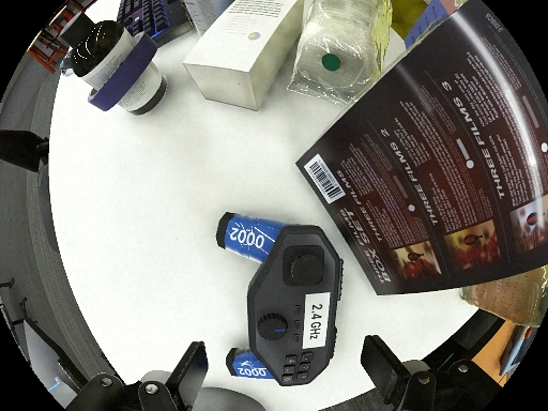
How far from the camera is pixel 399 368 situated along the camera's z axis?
52 millimetres

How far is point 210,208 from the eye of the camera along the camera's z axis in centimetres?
16.9

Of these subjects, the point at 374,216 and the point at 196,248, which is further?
the point at 196,248

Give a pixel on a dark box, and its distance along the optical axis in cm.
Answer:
[422, 184], 8.8 cm

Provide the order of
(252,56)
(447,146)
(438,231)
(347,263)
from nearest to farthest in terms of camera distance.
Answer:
(447,146) → (438,231) → (252,56) → (347,263)

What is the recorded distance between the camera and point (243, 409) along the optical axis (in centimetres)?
13.3

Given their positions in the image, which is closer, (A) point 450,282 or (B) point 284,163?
(A) point 450,282

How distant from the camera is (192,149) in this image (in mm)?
172

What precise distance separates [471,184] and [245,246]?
5.59 inches

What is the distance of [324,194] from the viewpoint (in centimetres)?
14.9

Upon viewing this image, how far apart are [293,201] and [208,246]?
0.08 m

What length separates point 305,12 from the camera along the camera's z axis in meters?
0.18

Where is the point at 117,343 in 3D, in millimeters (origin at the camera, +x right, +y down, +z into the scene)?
(-209, 183, 165)

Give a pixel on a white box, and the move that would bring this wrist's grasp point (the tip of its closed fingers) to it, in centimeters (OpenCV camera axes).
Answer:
(233, 44), offset (-3.7, -20.2, 1.8)

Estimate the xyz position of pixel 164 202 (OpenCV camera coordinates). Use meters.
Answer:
(-0.103, -0.003, 0.171)

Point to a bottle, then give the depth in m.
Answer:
(141, 86), 0.139 m

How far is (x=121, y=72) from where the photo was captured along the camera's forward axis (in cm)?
10.3

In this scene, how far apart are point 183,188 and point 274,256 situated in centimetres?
10.6

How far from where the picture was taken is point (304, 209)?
166 mm
